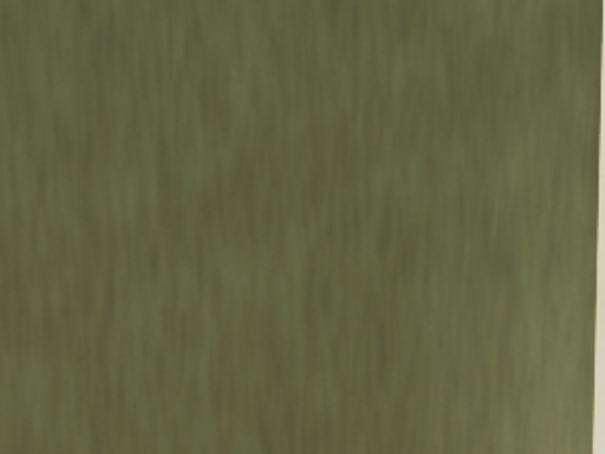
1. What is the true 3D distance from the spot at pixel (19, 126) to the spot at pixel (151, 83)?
30 mm
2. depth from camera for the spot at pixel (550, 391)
1095 mm
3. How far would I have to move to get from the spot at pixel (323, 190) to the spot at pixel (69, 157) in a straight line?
66 mm
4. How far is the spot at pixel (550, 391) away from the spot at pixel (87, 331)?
130 mm
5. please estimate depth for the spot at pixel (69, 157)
985 mm
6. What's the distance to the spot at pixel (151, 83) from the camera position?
988 mm
